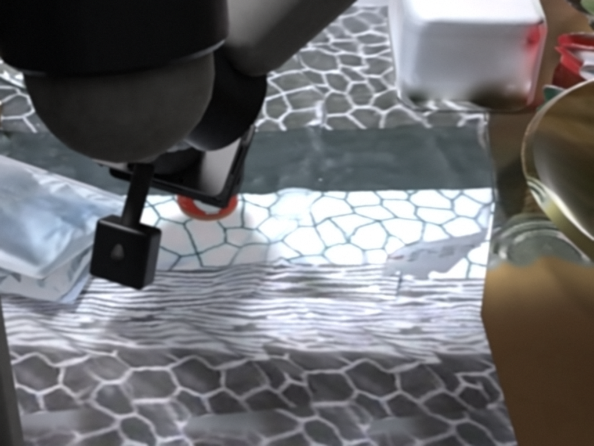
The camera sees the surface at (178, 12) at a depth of 44 cm.
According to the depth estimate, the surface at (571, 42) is 107 cm from the camera.
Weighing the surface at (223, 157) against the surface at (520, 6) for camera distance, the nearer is the surface at (223, 157).
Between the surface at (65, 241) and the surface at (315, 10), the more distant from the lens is the surface at (65, 241).
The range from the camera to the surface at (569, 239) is 83 cm.
